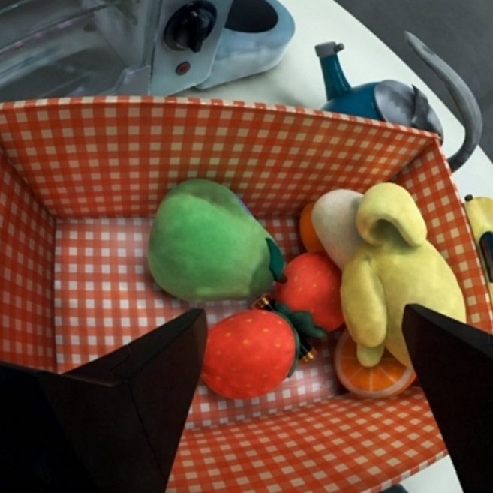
You point straight at the yellow plush toy located at 379,229 after moving 4.0 centimetres to the right and 1.7 centimetres up.
You point straight at the blue kettle located at 467,100 after moving 11.9 centimetres to the right and 9.4 centimetres up.
You point straight at the green plush toy located at 193,235 after moving 5.0 centimetres to the left and 1.5 centimetres up.
You point straight at the spot at pixel 229,229 after moving 3.4 centimetres to the left and 1.6 centimetres up.
You point straight at the strawberry plush toy located at 247,337 after moving 2.5 centimetres to the left and 3.3 centimetres down.
You point straight at the spot at pixel 360,94 after moving 5.2 centimetres to the right and 9.7 centimetres up.
The horizontal offset in the image from the tool tip to the spot at pixel 214,43 is 5.3 centimetres to the left.
The axial distance from the jaws to the green plush toy located at 193,235 is 5.4 centimetres.
